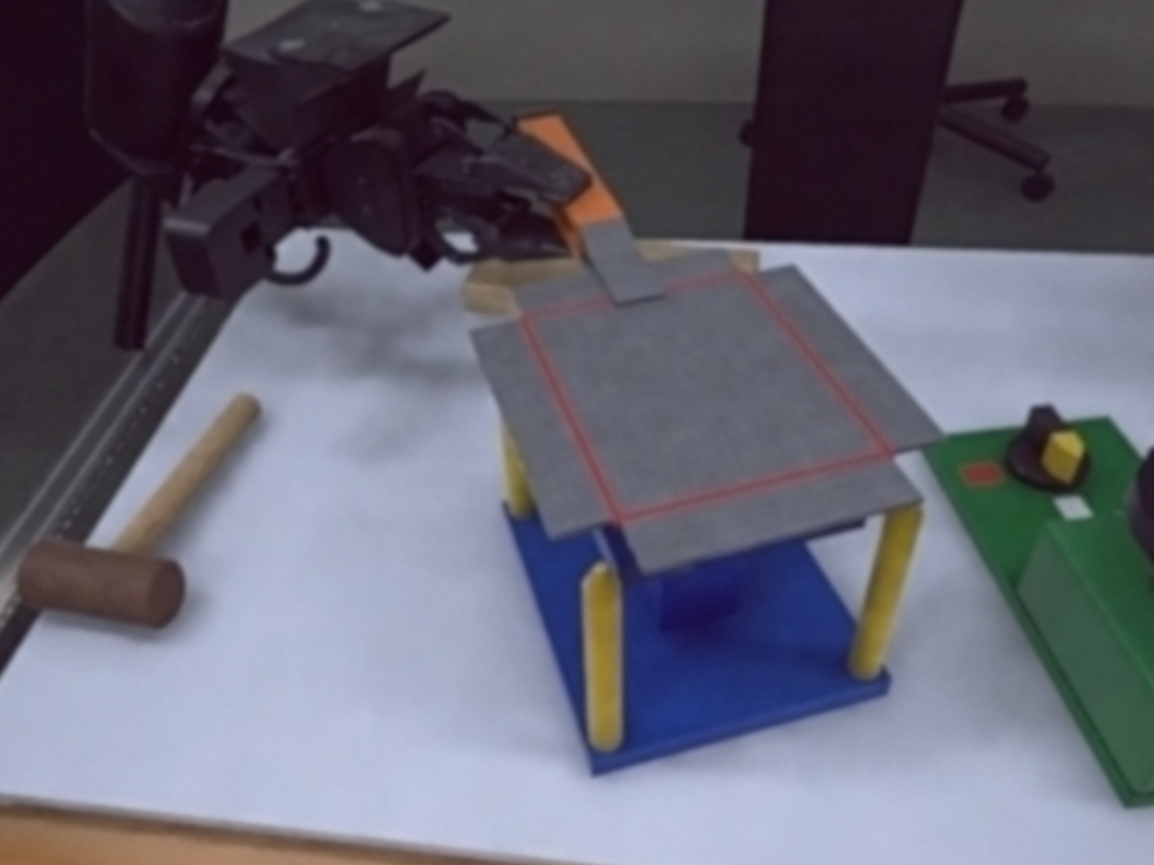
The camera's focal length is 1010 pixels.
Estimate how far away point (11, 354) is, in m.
1.765
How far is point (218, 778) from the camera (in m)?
0.455
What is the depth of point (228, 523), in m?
0.574
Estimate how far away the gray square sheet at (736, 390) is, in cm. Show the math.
Real size ≈ 15.9 cm
Opposite edges: (514, 447), (875, 355)
Size in the image = √((875 - 514)² + (447 - 355)²) = 373 px
Distance from the camera = focal length × real size / size in the image = 1010 × 15.9 / 373 = 43.1 cm
